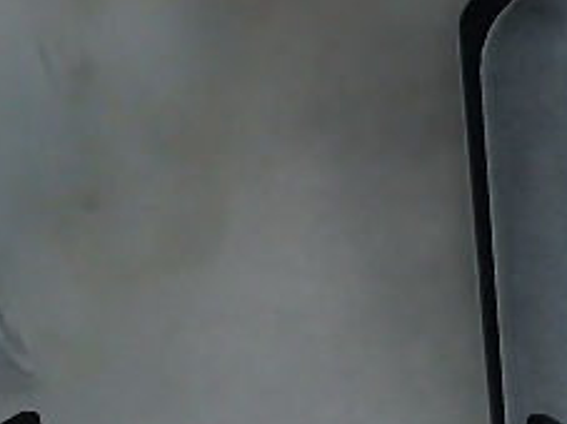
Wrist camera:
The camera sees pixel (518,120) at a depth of thirty-three centimetres.
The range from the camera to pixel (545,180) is thirty-three centimetres.
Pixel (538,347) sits thirty-six centimetres from the camera.
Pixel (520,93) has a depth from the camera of thirty-three centimetres.
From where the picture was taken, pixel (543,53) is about thirty-two centimetres away.
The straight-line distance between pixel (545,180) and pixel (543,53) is six centimetres.
